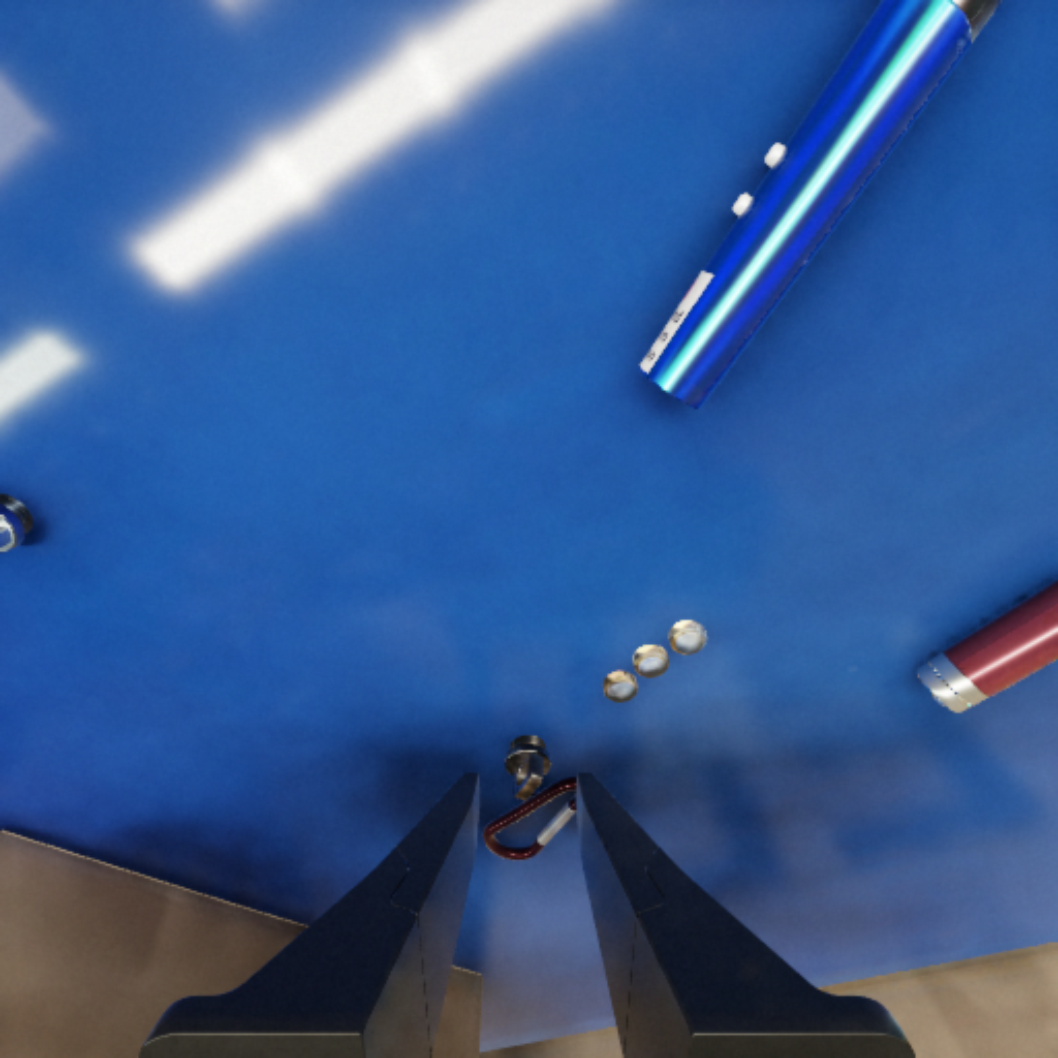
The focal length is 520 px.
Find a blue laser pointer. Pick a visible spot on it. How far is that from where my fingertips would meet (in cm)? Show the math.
Where the fingertips would meet: pixel (528, 782), depth ~ 13.9 cm
Blue laser pointer: pixel (895, 89), depth ~ 6.6 cm
Ahead = object depth - fingertip depth = 6.6 - 13.9 = -7.3 cm
Right of the fingertips ~ 4.6 cm
Down from the fingertips ~ -12.3 cm
Total distance = sqrt(ahead**2 + right**2 + down**2) = sqrt((-7.3)**2 + 4.6**2 + (-12.3)**2) = 15.0 cm
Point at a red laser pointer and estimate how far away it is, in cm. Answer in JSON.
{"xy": [997, 647], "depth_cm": 11.7}
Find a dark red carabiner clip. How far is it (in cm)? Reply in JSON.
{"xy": [542, 794], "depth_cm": 15.6}
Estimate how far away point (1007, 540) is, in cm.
11.3
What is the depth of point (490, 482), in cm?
10.7
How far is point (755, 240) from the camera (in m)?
0.075
